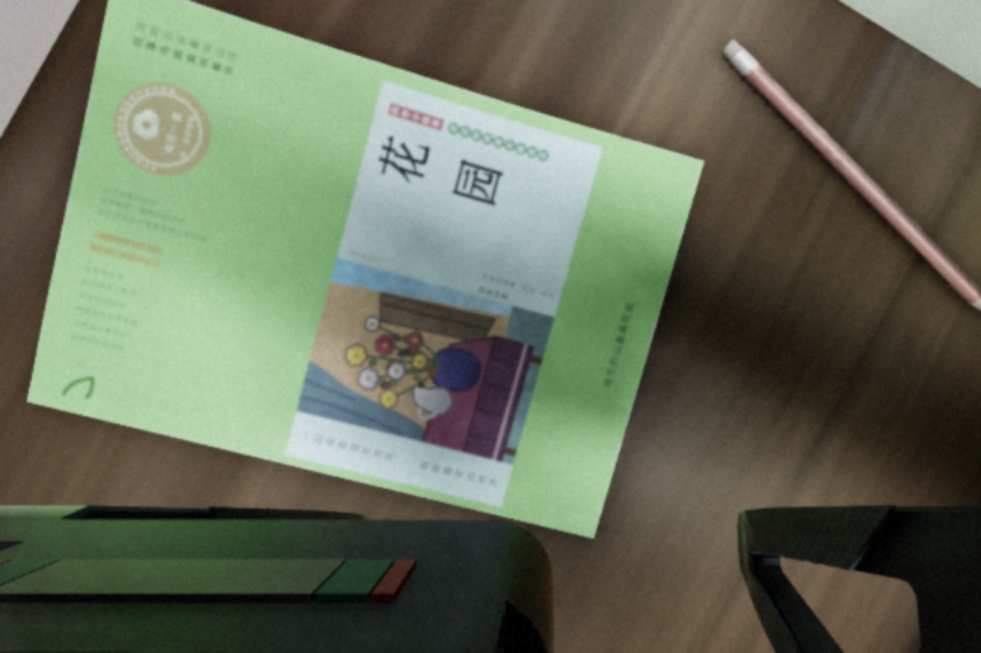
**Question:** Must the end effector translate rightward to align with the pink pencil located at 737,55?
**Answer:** yes

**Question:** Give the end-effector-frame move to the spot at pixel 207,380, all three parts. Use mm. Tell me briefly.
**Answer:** About 139 millimeters left, 38 millimeters up and 61 millimeters forward.

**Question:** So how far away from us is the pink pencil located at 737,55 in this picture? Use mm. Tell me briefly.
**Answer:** The pink pencil located at 737,55 sits about 199 millimeters away.

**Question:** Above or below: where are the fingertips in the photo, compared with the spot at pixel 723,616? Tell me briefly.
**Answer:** In the photo, the fingertips are above the spot at pixel 723,616.

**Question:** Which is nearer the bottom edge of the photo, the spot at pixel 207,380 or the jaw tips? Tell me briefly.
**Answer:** The jaw tips are closer to the bottom edge than the spot at pixel 207,380.

